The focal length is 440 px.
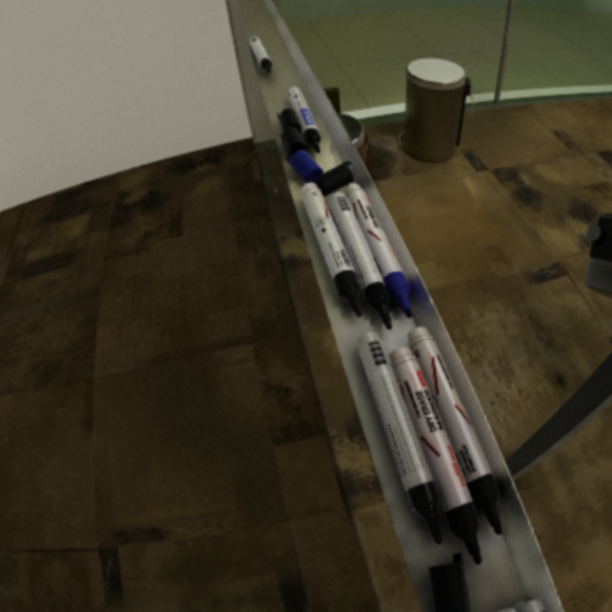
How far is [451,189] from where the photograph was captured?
1530 mm

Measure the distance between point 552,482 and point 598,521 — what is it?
0.544 ft

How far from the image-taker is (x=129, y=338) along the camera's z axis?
1302 mm

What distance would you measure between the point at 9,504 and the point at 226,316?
2.938ft

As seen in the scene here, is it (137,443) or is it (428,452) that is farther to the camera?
(137,443)

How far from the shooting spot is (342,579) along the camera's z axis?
2.825ft

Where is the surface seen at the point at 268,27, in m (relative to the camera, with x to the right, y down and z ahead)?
(-0.068, -0.447, 0.614)

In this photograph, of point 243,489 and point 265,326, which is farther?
point 265,326

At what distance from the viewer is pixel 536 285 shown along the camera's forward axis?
4.086 feet

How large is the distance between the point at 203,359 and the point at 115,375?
0.934ft

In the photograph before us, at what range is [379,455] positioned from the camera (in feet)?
0.752

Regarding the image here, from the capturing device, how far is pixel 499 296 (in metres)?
1.240

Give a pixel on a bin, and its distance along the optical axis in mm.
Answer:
(439,115), 1442 mm

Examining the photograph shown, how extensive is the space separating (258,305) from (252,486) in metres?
0.540

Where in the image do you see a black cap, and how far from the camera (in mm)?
[453, 608], 164 mm

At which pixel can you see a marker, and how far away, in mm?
[411,385], 236 mm

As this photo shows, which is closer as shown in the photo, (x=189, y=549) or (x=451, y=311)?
(x=189, y=549)

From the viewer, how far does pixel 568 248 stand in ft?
4.307

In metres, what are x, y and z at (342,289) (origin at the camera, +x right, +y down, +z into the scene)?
(0.023, -0.010, 0.281)

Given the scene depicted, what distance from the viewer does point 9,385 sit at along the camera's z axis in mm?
1238
